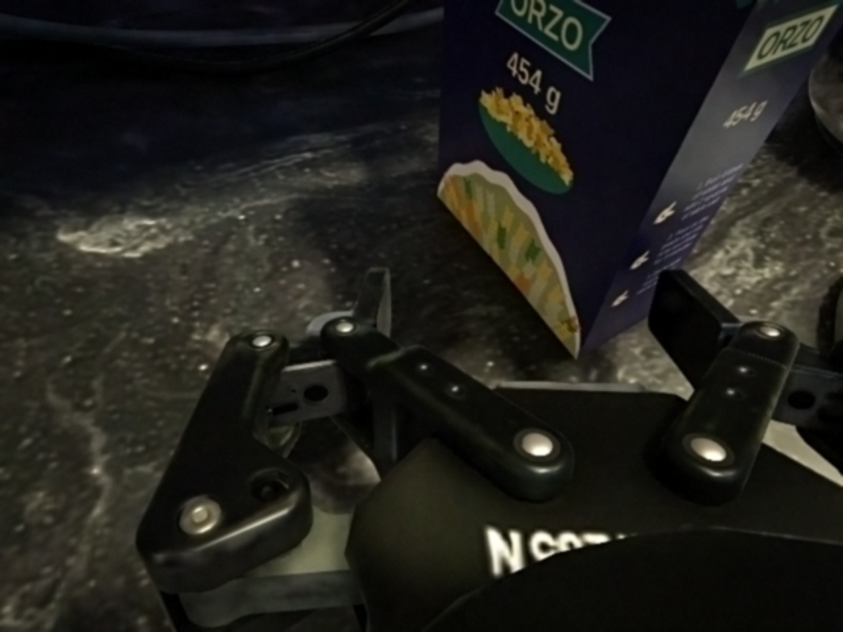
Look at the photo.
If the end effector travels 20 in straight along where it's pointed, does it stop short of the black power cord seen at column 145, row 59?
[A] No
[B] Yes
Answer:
A
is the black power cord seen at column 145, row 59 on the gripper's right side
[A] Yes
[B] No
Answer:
B
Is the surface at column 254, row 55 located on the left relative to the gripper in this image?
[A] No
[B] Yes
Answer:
B
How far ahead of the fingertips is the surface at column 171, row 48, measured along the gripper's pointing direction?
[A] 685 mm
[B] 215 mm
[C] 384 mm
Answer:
B
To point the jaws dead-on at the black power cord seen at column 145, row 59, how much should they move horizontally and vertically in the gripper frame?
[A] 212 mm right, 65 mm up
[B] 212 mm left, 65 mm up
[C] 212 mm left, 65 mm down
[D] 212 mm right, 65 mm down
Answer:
B
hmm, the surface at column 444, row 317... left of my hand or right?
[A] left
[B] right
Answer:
A
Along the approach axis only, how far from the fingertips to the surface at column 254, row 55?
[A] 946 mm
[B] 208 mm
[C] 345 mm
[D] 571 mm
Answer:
B
